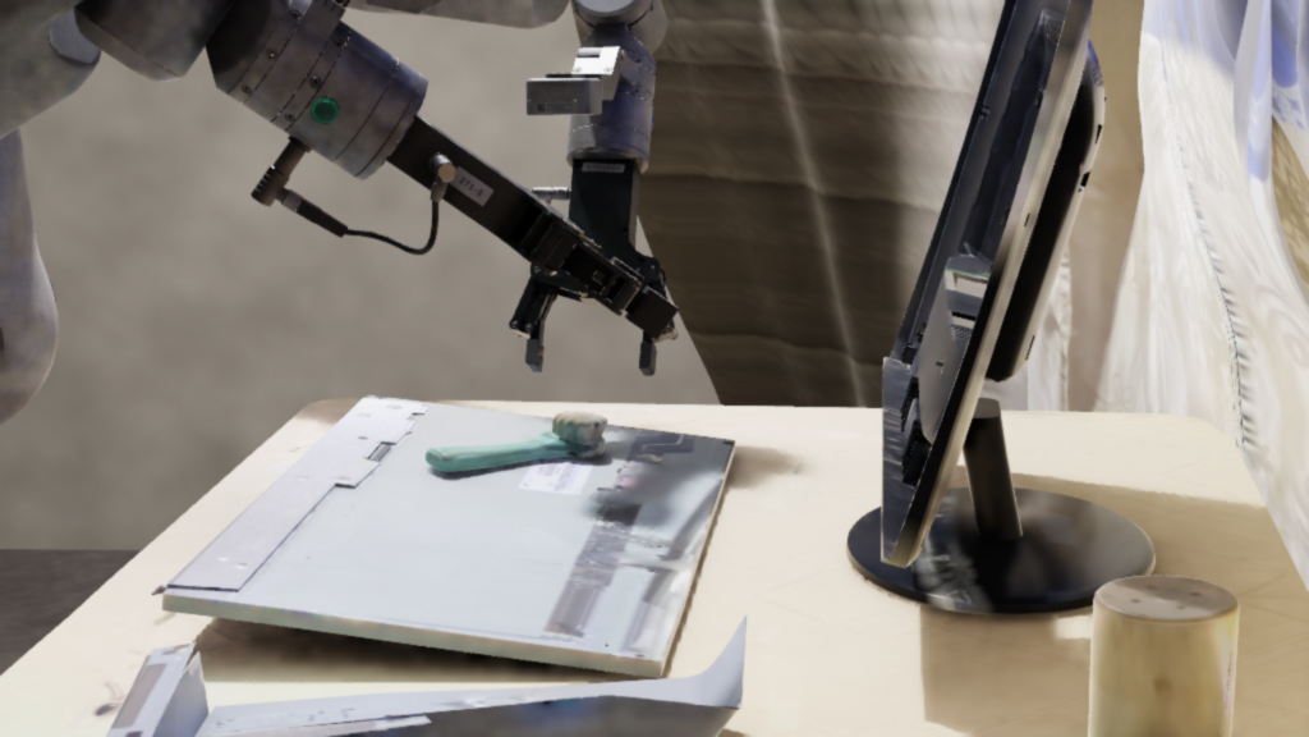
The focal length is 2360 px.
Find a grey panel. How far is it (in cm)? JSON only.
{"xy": [339, 530], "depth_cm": 137.3}
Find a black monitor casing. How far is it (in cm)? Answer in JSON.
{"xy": [923, 417], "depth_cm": 132.0}
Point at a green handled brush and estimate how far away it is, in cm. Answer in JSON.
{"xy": [573, 430], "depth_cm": 156.7}
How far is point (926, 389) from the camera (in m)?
1.353
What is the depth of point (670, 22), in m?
2.451
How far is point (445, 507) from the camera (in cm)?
143.8
